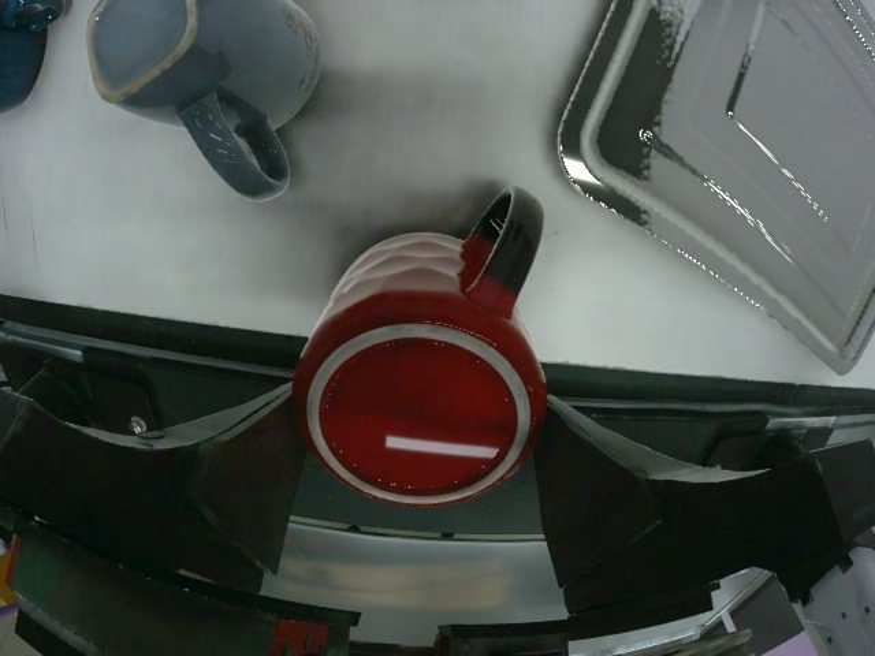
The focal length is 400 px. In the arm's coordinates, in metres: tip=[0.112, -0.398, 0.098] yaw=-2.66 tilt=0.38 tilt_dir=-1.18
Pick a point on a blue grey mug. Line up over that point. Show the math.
Blue grey mug: at (152, 53)
Spot straight below the gripper: (422, 308)
Gap right in the picture ≈ -0.079 m
Gap up in the picture ≈ 0.110 m
Picture right, in the arm's axes = (cos(yaw), sin(yaw)) = (cos(-2.66), sin(-2.66)) = (-0.886, -0.463)
Picture up, in the arm's axes = (-sin(yaw), cos(yaw)) = (0.463, -0.886)
Move = gap right · picture right + gap up · picture up = -0.079 · (-0.886, -0.463) + 0.110 · (0.463, -0.886) = (0.121, -0.061) m
Goal = tip + move = (0.112, -0.398) + (0.121, -0.061) = (0.233, -0.459) m
Distance to move = √(0.121² + (-0.061)²) = 0.136 m
Lined up already (within 0.02 m)? 0.136 ≥ 0.02, so no
